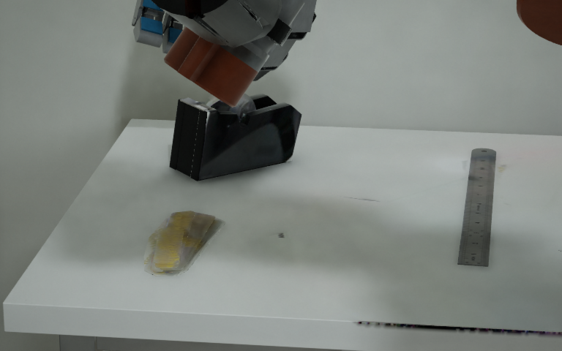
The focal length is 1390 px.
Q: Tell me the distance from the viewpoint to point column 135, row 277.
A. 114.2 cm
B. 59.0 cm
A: A
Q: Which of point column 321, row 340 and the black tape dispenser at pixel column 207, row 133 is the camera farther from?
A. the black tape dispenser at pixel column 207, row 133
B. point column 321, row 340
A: A
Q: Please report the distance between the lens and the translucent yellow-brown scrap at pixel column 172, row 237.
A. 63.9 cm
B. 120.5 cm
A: B
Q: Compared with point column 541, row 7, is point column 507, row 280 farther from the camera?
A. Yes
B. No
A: A
